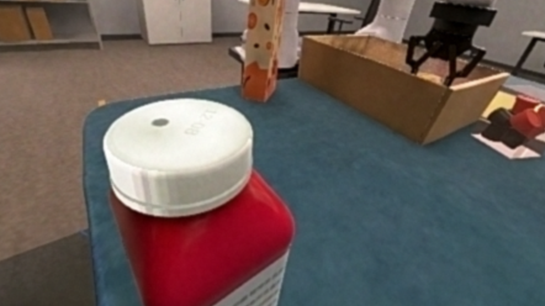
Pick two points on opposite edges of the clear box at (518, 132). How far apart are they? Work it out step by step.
Actual size ≈ 13.2 cm
Opposite edges: (505, 155), (544, 90)
Size in pixels = √((544 - 505)² + (155 - 90)²) = 76 px
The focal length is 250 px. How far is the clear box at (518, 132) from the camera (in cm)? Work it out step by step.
Depth = focal length × actual size / size in pixels = 250 × 13.2 / 76 = 43.4 cm
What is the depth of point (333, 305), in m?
0.207
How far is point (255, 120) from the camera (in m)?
0.461
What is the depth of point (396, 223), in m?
0.288
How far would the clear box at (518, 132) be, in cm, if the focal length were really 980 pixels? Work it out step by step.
Depth = focal length × actual size / size in pixels = 980 × 13.2 / 76 = 170.2 cm
